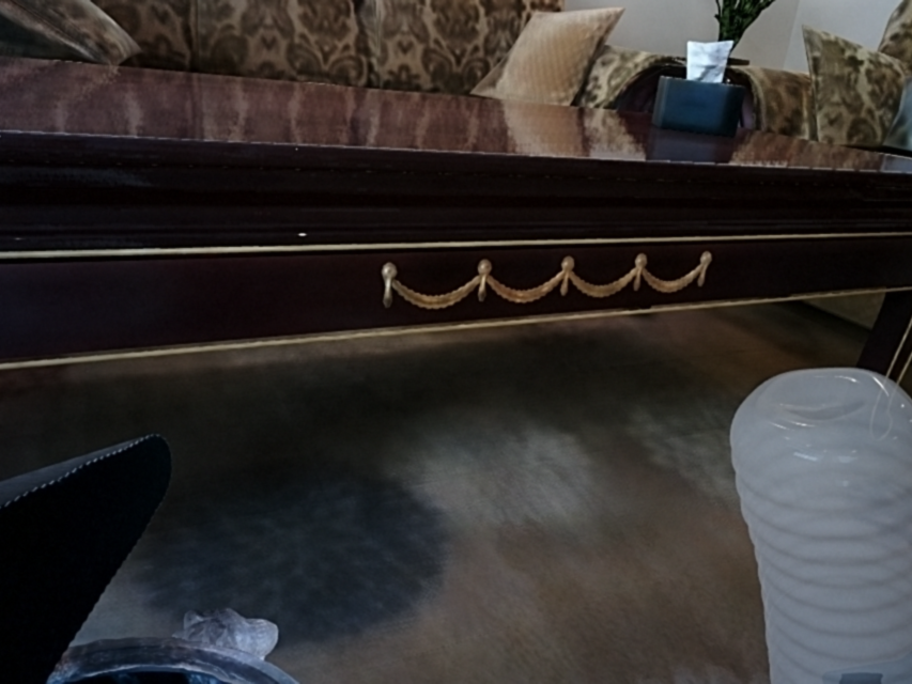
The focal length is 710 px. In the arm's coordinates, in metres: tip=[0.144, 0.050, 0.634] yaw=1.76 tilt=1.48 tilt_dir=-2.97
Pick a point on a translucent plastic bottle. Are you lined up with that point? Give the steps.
Translucent plastic bottle: pixel (809, 468)
Going straight down, the gripper lands: below the image
Gap right in the image ≈ 0.079 m
Gap up in the image ≈ 0.083 m
Image right, in the arm's axes = (cos(yaw), sin(yaw)) = (cos(1.76), sin(1.76)) = (-0.188, 0.982)
Image up, in the arm's axes = (-sin(yaw), cos(yaw)) = (-0.982, -0.188)
Move = gap right * image right + gap up * image up = 0.079 * (-0.188, 0.982) + 0.083 * (-0.982, -0.188) = (-0.096, 0.062) m
New position = tip + move = (0.144, 0.050) + (-0.096, 0.062) = (0.048, 0.112) m
Length of the move = sqrt((-0.096)^2 + 0.062^2) = 0.114 m
Lined up (within 0.02 m)? 0.114 >= 0.02, so no
